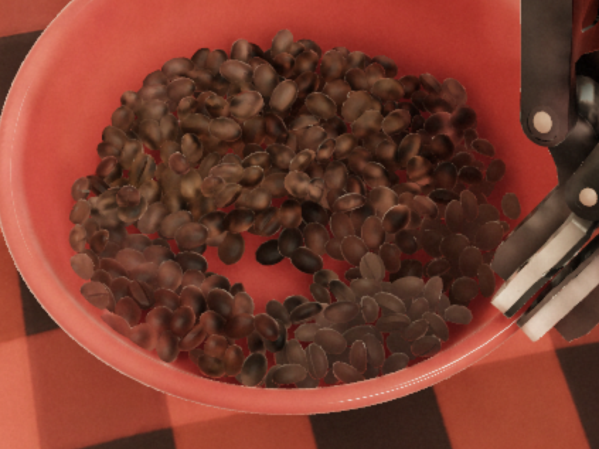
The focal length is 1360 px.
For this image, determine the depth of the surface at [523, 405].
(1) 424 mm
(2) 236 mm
(1) 424 mm
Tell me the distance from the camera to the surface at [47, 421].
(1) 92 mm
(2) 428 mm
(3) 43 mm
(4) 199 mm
(2) 428 mm
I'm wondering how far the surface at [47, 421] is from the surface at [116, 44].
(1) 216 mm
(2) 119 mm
(2) 119 mm
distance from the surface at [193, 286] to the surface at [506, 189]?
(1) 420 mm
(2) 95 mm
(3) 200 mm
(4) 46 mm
(2) 95 mm
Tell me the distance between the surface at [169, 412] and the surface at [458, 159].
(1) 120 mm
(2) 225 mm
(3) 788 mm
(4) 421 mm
(1) 120 mm
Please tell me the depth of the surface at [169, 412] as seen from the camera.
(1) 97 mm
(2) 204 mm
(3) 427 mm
(3) 427 mm
